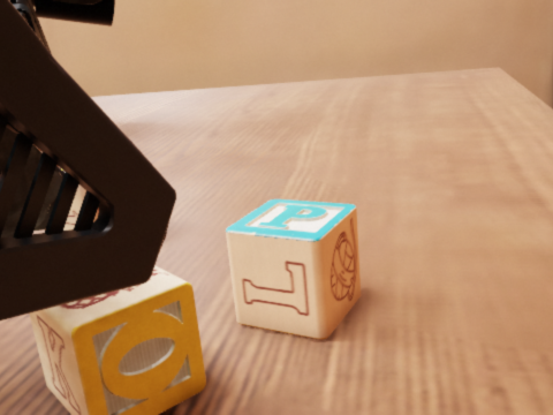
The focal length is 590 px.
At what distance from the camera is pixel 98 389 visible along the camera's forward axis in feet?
0.414

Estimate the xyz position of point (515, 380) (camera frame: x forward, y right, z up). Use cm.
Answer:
(14.0, 5.6, -4.1)

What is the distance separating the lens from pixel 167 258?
9.11 inches

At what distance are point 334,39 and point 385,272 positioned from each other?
23.66 inches

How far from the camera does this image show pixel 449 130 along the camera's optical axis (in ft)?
1.331

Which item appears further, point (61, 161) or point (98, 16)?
point (98, 16)

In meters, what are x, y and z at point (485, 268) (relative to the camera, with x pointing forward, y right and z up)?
(0.199, 0.070, -0.020)

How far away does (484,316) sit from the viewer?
169 mm

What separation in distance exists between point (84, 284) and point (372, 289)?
4.57 inches

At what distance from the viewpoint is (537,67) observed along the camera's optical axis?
73.4 cm

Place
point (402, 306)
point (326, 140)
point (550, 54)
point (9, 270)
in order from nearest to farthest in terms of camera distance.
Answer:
point (9, 270) < point (402, 306) < point (326, 140) < point (550, 54)

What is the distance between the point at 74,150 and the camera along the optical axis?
0.087 meters

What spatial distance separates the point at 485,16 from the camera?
28.35 inches

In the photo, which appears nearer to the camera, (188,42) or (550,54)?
(550,54)

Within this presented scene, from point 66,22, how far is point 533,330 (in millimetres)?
800

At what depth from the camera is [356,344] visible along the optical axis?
161 millimetres

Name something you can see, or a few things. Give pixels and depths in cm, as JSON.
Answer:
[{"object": "blue topped letter cube", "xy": [286, 274], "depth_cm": 16.2}]

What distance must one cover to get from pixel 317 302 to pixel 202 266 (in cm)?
7.2
